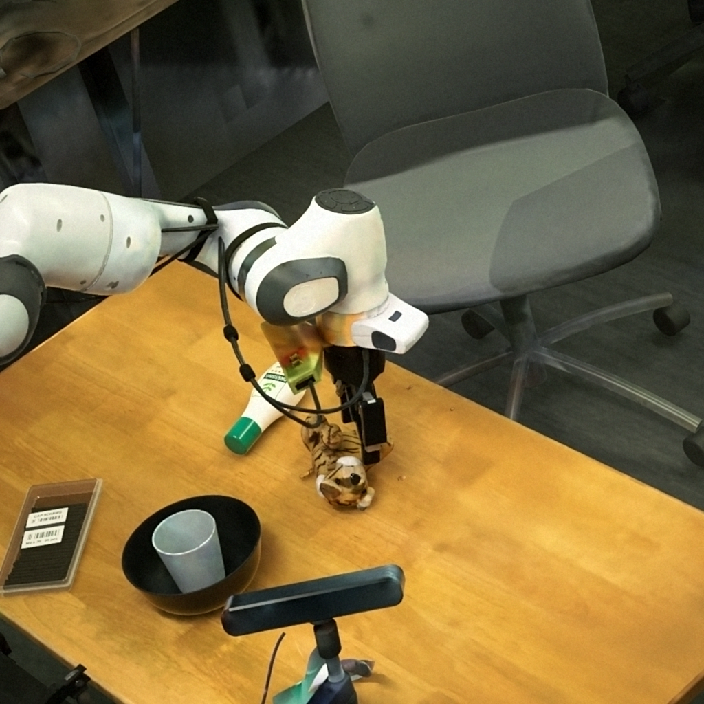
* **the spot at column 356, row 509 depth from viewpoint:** 9ft.
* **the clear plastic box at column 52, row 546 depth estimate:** 9ft.
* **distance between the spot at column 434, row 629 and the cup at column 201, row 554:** 1ft.
